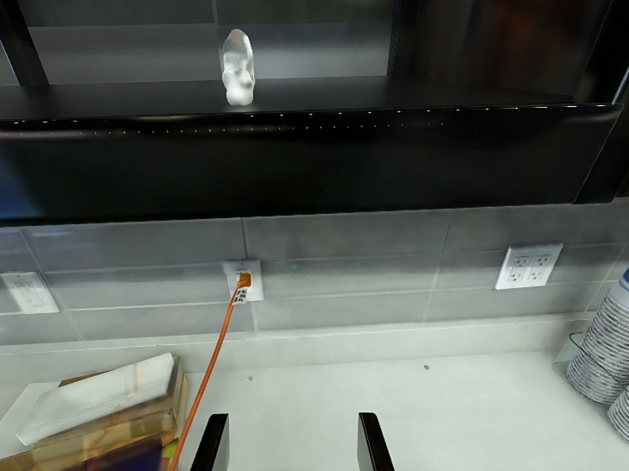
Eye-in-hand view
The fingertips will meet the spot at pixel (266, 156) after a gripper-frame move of 0.5 in to the left, 4.5 in up and 1.0 in forward.
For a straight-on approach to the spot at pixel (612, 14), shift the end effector 5.9 in to the right and 7.1 in up.
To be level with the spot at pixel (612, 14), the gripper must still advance 1.3 in.
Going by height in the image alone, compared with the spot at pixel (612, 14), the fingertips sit lower.
